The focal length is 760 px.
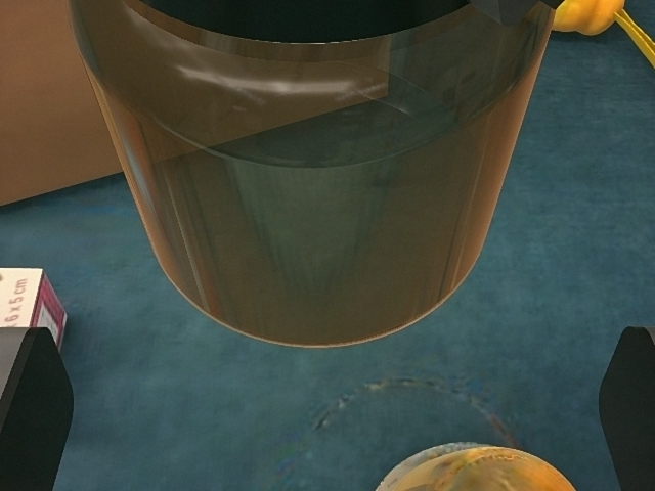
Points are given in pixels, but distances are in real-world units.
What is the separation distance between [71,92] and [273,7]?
0.276 m

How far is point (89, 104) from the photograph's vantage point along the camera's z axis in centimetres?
35.0

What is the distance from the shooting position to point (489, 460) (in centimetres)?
27.7

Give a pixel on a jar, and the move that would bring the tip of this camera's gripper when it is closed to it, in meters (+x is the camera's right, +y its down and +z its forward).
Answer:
(309, 135), offset (-0.004, -0.029, -0.022)

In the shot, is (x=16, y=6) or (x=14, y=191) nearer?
(x=16, y=6)

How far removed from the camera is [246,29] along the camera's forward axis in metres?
0.093

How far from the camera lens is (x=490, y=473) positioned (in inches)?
10.73

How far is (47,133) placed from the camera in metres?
0.357

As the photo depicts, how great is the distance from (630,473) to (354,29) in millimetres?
74

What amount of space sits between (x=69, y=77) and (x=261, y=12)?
0.268 m

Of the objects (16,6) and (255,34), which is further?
(16,6)

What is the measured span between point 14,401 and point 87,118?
0.279m

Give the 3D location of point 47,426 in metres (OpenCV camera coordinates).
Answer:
(-0.041, 0.027, 0.112)

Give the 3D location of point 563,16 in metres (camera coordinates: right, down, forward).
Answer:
(0.138, -0.134, 0.445)

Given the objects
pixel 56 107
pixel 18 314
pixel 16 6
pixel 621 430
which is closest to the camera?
pixel 621 430

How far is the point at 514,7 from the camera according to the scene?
0.094m

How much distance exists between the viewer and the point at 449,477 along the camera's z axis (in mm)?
272

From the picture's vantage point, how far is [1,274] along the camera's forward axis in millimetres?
325
